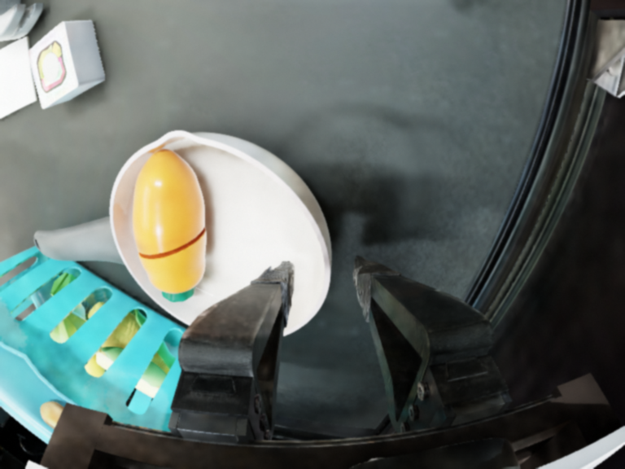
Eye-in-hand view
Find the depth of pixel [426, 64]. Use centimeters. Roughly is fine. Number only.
11
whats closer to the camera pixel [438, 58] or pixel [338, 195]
pixel [438, 58]
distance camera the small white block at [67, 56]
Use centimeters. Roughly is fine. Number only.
10
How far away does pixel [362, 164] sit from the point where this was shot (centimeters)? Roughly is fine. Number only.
14
